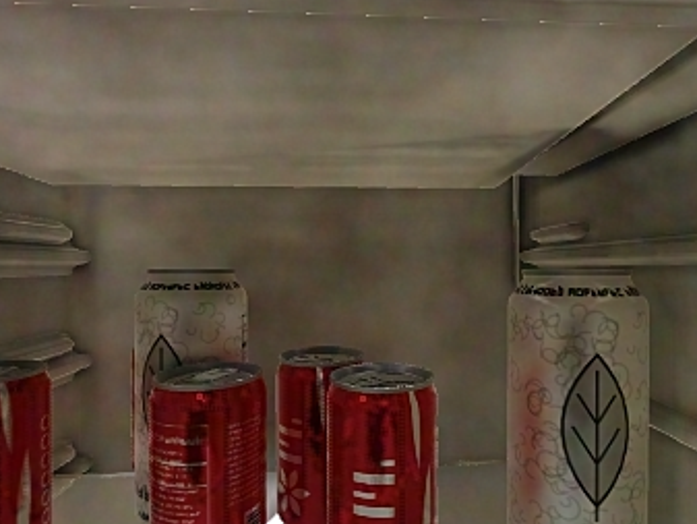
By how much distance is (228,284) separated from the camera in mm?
279

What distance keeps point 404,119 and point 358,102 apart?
0.027m

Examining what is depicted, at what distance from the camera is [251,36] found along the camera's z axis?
0.465 ft

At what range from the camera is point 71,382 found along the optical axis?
381 mm

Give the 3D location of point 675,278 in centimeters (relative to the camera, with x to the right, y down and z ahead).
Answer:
(16.5, 0.8, 20.5)

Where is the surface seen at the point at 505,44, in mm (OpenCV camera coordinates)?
(53, -71, 140)

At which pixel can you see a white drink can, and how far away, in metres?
(553, 508), 0.191 metres

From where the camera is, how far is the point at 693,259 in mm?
188

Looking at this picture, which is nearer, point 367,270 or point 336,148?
point 336,148

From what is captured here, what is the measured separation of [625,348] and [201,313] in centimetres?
22.1

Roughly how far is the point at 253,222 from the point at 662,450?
0.330 metres

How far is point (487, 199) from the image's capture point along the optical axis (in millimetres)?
388

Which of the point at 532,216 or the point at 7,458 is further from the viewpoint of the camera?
the point at 532,216

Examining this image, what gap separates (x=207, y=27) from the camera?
13.8 cm

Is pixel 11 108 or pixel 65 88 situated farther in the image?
pixel 11 108

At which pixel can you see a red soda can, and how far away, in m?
(371, 462), 0.193 m

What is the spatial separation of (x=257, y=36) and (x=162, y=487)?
19.4cm

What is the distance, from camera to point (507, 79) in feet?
0.536

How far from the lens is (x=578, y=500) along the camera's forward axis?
0.606 feet
